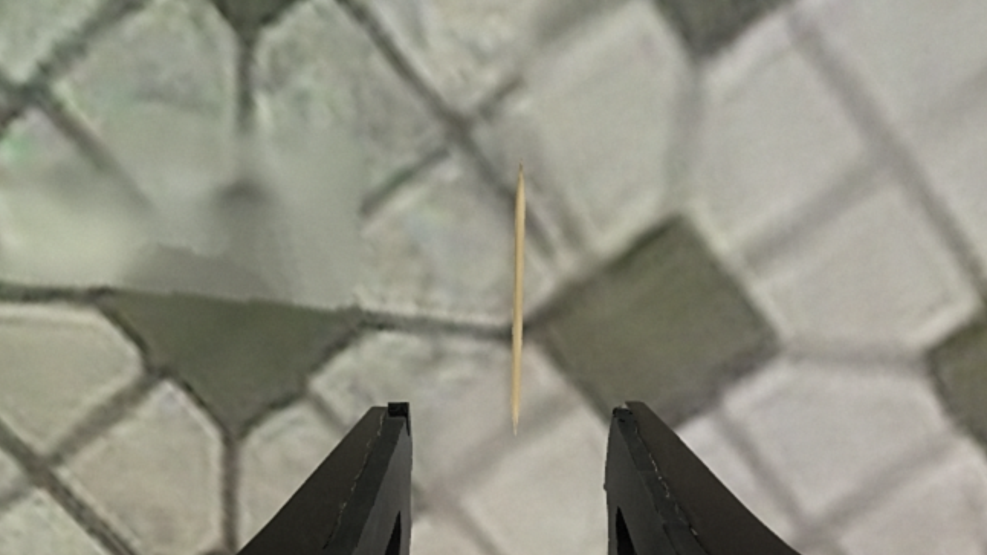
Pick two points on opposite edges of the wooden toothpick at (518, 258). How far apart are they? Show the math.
True span ≈ 6.0 cm
Opposite edges: (514, 432), (521, 159)
Span in the image = sqrt((521 - 514)^2 + (432 - 159)^2) = 273 px
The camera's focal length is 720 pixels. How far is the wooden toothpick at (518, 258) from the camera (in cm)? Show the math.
Depth = focal length * true span / span in the image = 720 * 6.0 / 273 = 15.8 cm
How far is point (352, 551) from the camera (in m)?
0.062
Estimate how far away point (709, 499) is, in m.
0.070
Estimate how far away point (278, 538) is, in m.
0.065
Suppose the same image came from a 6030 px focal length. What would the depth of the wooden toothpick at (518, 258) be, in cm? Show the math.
Depth = focal length * true span / span in the image = 6030 * 6.0 / 273 = 132.5 cm
